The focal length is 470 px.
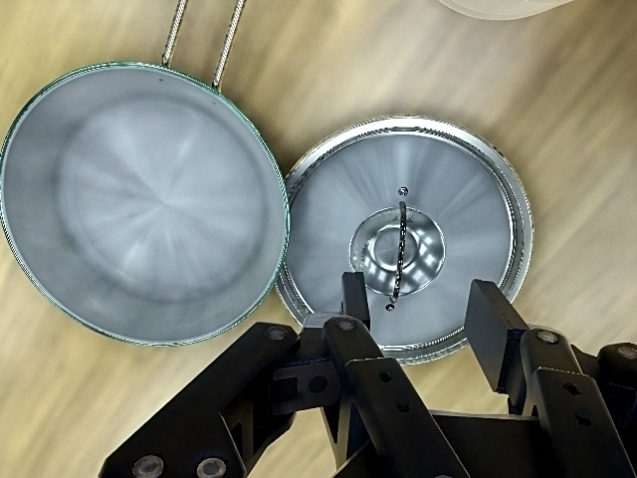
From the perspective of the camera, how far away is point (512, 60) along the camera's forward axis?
7.59 inches

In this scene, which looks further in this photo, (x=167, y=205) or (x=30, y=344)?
(x=30, y=344)

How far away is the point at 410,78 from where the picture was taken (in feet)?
0.644

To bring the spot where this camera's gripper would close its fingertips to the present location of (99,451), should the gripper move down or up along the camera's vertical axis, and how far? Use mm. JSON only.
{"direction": "down", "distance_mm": 100}

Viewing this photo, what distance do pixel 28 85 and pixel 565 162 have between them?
238 mm

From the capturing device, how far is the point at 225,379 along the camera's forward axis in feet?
0.328

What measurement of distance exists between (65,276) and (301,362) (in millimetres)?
148

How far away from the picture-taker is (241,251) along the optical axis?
222 millimetres

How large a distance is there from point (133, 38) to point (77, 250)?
100 millimetres

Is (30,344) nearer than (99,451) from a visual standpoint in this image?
Yes

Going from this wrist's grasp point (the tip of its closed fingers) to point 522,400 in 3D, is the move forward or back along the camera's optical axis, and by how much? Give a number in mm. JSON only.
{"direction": "back", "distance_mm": 45}

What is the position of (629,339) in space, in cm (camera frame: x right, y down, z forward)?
(15.5, 5.0, 23.2)

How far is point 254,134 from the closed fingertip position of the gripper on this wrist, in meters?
0.087

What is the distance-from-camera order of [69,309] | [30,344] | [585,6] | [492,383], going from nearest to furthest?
[492,383], [585,6], [69,309], [30,344]

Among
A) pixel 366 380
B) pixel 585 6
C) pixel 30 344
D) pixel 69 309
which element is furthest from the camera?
pixel 30 344

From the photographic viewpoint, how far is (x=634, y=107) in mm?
197

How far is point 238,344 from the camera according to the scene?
113mm

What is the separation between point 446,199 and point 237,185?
3.70 inches

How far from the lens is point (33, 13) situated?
7.60 inches

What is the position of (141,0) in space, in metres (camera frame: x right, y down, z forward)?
(-0.072, -0.097, 0.190)

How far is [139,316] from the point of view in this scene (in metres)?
0.220

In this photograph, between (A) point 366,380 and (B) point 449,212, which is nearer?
(A) point 366,380

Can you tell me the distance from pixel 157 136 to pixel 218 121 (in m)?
0.029

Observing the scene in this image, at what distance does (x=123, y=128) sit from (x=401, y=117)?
0.121 m

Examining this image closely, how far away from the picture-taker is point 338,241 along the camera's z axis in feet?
0.698

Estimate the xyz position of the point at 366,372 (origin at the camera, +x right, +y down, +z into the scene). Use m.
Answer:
(0.010, 0.028, 0.097)

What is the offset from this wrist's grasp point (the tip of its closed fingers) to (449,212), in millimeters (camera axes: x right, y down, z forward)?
(23, -34, 36)
